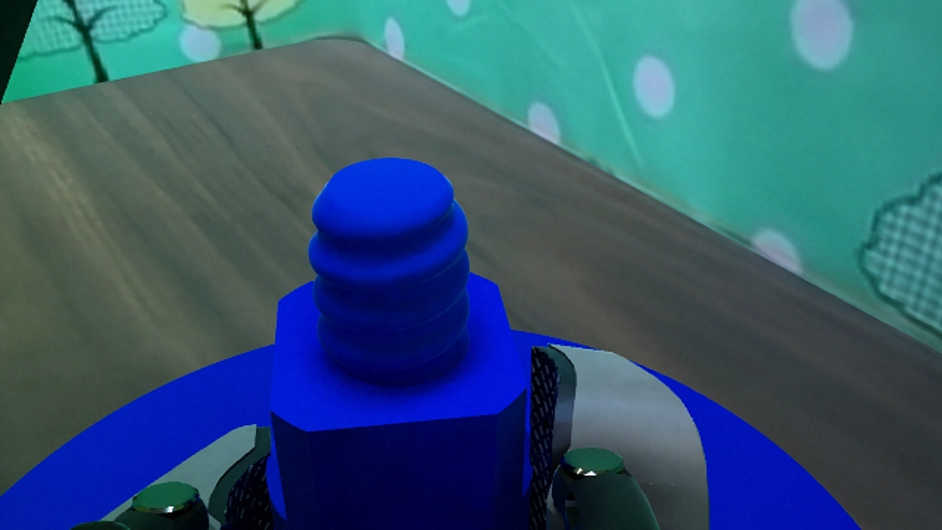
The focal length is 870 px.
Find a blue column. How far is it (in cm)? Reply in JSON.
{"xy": [449, 430], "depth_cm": 11.6}
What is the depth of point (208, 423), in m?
0.215
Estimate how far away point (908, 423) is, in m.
0.284
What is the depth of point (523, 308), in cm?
33.8
